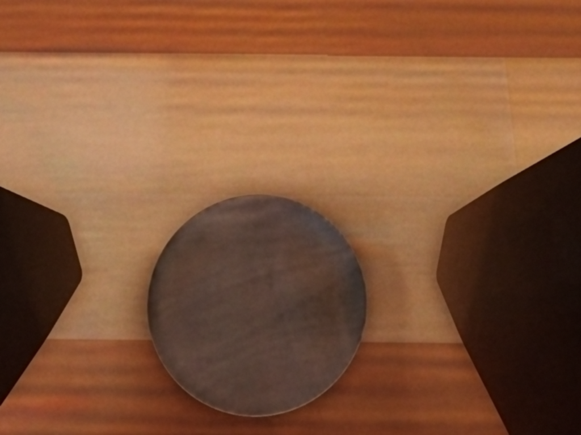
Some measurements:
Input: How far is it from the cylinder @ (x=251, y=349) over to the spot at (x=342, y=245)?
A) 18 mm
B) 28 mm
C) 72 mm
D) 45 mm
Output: A) 18 mm
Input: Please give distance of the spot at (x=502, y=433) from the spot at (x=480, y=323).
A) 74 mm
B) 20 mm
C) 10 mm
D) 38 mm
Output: D) 38 mm
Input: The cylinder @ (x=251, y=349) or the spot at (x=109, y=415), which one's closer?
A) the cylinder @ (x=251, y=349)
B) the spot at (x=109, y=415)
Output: A) the cylinder @ (x=251, y=349)
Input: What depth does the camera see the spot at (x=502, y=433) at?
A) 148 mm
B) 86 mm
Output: B) 86 mm
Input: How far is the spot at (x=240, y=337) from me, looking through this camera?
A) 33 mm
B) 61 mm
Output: B) 61 mm
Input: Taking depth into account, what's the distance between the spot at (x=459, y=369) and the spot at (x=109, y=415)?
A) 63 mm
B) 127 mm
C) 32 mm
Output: A) 63 mm
